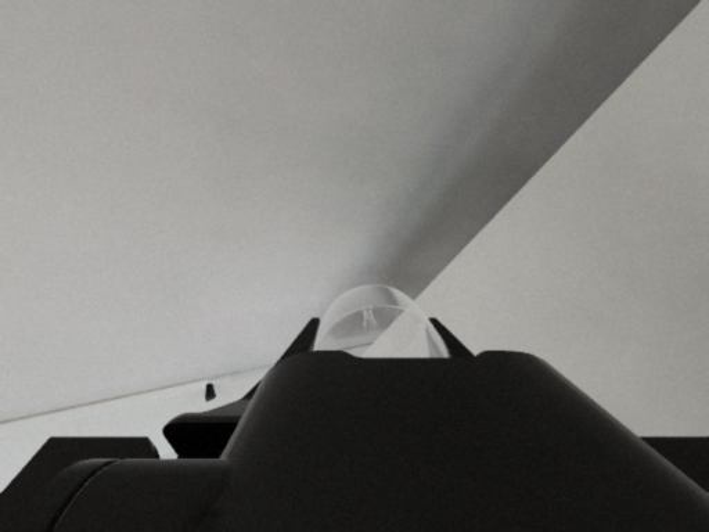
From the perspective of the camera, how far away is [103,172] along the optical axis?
31.1 cm

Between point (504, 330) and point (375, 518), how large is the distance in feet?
1.14

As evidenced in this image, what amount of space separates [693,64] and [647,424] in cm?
26.6

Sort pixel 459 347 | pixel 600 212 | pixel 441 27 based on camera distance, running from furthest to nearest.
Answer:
1. pixel 441 27
2. pixel 600 212
3. pixel 459 347

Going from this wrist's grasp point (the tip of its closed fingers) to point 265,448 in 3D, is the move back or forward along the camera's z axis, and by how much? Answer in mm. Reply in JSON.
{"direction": "back", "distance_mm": 127}

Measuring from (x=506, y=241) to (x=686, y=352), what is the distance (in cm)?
15.8

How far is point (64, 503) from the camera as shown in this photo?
21mm

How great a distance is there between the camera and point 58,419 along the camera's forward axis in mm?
701

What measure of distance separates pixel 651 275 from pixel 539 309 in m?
0.09

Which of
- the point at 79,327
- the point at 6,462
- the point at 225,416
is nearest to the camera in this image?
the point at 225,416

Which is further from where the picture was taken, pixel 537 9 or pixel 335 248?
pixel 335 248

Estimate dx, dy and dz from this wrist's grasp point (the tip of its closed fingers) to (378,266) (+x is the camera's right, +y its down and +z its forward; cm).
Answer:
(5.3, -3.0, 55.3)

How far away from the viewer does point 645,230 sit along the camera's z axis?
216mm

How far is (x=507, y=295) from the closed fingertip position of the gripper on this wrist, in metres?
0.23

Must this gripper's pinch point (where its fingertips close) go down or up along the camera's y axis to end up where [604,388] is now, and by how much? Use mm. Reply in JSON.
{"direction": "down", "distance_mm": 75}

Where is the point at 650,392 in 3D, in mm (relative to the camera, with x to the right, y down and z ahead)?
(232, 99, 218)

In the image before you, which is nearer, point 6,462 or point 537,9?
point 537,9

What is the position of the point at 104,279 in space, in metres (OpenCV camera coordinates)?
(-0.381, 0.020, 0.425)

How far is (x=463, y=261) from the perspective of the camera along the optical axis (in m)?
0.36

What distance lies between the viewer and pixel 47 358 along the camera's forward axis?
0.52m

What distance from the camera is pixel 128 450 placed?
70mm

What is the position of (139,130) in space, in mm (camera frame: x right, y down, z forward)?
(-226, -142, 293)

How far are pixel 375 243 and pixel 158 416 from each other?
0.97 meters

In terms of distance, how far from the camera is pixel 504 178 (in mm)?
603

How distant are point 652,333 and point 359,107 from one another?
37.0cm

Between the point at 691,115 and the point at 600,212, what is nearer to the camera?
the point at 691,115

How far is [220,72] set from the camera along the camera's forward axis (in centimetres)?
27.9
